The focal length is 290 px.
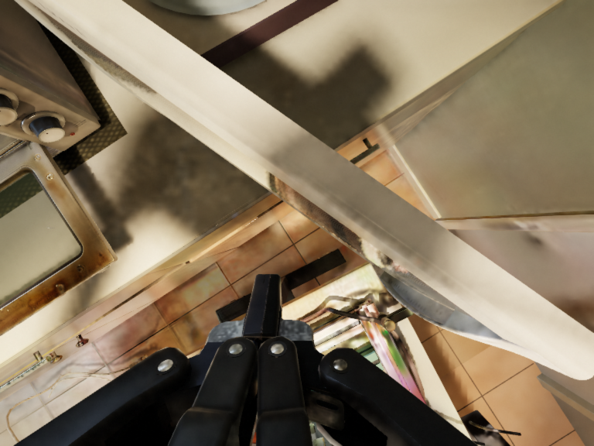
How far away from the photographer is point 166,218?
0.449 m

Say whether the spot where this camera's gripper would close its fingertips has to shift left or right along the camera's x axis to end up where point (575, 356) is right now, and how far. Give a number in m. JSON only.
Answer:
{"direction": "right", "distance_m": 0.143}

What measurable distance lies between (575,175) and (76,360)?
6.505ft

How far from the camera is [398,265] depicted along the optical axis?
19.2cm

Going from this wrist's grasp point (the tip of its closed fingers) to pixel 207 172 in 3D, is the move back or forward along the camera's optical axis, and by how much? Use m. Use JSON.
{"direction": "forward", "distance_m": 0.315}

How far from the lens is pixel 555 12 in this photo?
1.580 feet

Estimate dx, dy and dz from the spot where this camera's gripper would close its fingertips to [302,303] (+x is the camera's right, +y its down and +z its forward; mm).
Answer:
(24, 137, 464)

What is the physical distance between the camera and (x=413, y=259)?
141 mm

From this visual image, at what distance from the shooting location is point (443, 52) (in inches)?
17.44

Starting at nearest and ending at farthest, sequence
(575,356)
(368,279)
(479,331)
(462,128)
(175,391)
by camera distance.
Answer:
(175,391) < (575,356) < (479,331) < (368,279) < (462,128)

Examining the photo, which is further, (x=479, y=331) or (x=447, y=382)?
(x=447, y=382)

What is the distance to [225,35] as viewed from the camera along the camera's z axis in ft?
1.272

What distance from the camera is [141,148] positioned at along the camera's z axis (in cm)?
45.1

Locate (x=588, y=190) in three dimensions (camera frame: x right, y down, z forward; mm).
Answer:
(617, -68, 611)

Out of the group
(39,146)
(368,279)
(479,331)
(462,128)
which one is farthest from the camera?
(462,128)

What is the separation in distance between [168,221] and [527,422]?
5.955ft

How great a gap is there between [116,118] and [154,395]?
1.620 ft

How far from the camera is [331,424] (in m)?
0.085

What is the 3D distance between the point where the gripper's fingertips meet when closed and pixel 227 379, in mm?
57

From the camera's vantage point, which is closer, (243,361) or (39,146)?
(243,361)

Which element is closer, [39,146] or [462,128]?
[39,146]

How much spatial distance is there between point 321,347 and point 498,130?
0.688 meters

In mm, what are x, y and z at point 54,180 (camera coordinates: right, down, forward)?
(-321, -57, 382)

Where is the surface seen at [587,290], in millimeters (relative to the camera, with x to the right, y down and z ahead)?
(802, 187, 796)

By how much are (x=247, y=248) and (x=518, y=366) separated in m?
1.389

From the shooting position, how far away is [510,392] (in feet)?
4.421

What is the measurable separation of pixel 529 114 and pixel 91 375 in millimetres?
1935
